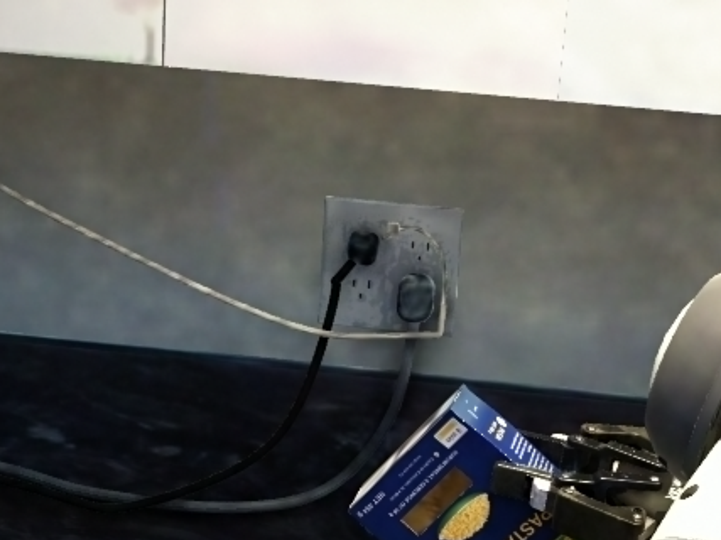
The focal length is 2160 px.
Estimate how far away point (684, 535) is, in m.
0.761
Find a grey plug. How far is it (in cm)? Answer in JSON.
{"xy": [409, 291], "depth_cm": 179.5}
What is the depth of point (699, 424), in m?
0.859
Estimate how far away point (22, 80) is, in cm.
179.6
